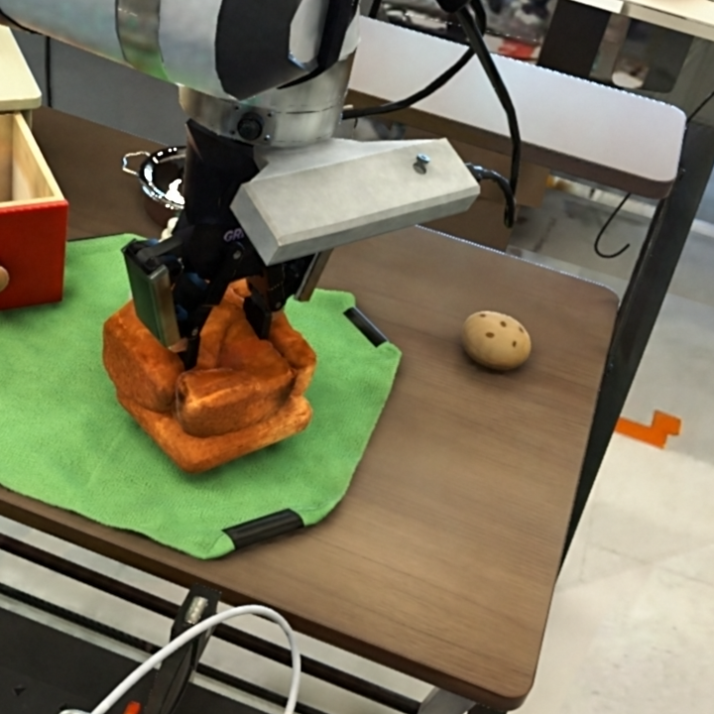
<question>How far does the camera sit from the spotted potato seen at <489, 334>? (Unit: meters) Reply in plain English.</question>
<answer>Approximately 0.863 meters.</answer>
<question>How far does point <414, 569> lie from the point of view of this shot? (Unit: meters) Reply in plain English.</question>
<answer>0.708 meters or so.</answer>
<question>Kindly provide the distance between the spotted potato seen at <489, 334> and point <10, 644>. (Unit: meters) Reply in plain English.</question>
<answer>They're about 0.422 meters apart.</answer>
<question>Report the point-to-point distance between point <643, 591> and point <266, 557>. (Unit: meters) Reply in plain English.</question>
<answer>My estimate is 1.146 meters.</answer>
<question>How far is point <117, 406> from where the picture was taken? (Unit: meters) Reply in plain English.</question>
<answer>0.763 meters, roughly.</answer>
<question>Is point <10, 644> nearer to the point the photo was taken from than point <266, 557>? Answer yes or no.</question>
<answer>Yes.</answer>
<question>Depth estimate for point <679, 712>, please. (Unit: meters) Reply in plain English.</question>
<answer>Approximately 1.556 meters.</answer>
